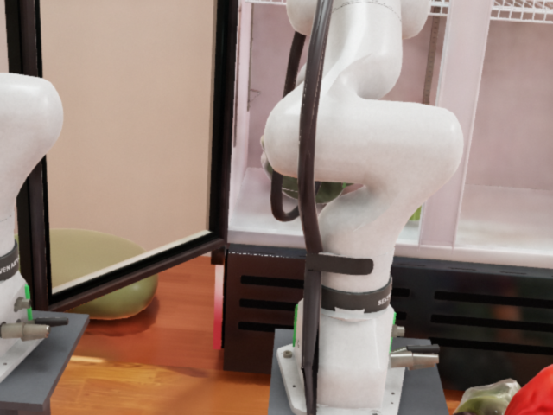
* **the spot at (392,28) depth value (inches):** 43.2
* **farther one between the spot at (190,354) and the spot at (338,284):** spot at (190,354)
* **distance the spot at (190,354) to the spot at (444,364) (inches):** 24.0
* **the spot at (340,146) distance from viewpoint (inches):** 39.5
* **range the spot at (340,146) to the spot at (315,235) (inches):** 4.8
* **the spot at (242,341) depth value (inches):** 72.1
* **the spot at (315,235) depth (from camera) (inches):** 40.9
